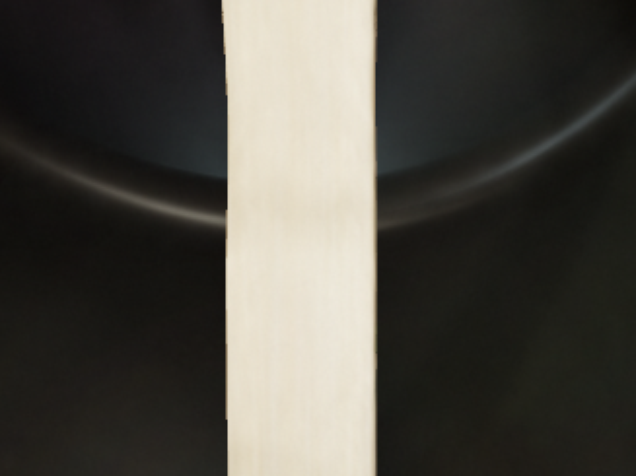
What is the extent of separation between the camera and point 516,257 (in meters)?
0.152

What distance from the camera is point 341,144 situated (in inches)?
3.67

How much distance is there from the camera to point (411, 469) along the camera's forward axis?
12.7cm

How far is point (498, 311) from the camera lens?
144 mm

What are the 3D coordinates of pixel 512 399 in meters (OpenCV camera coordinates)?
(0.036, 0.030, 0.128)

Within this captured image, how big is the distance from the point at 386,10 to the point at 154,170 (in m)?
0.069

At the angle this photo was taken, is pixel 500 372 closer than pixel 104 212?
Yes

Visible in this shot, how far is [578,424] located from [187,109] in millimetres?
107

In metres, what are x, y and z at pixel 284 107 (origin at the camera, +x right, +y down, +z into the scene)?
(-0.004, -0.017, 0.093)

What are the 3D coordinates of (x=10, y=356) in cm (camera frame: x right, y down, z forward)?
(-5.9, 2.3, 14.2)

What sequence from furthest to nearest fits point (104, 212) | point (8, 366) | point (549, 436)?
point (104, 212), point (8, 366), point (549, 436)

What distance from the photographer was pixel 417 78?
0.156 metres

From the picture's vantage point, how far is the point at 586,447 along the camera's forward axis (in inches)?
4.46

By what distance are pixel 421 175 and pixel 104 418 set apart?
0.089 m

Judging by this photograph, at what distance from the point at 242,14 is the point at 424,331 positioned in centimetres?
8.3

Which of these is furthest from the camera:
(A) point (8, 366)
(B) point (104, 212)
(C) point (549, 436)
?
(B) point (104, 212)

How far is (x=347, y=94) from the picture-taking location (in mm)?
91

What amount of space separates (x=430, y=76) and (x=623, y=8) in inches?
1.62

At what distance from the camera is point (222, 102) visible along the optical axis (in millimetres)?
164

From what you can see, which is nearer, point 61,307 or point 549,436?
point 549,436

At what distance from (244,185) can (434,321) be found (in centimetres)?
6.9

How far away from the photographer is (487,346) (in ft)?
0.458

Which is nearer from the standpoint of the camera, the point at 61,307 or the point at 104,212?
the point at 61,307
